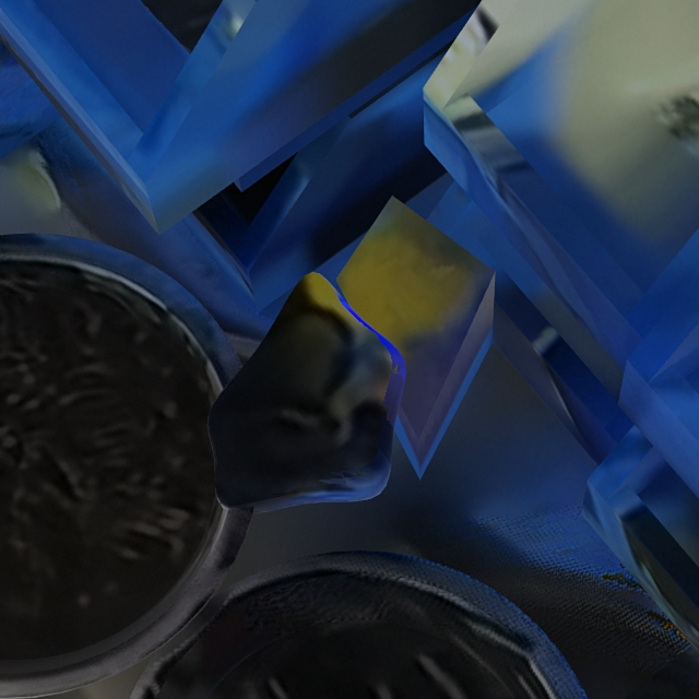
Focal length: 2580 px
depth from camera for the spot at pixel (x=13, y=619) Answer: approximately 108.8 cm
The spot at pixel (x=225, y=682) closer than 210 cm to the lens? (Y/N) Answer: Y
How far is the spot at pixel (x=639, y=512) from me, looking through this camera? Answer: approximately 108.2 cm
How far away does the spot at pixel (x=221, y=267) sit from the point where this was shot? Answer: approximately 117.9 cm
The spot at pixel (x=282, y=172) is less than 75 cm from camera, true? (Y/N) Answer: N
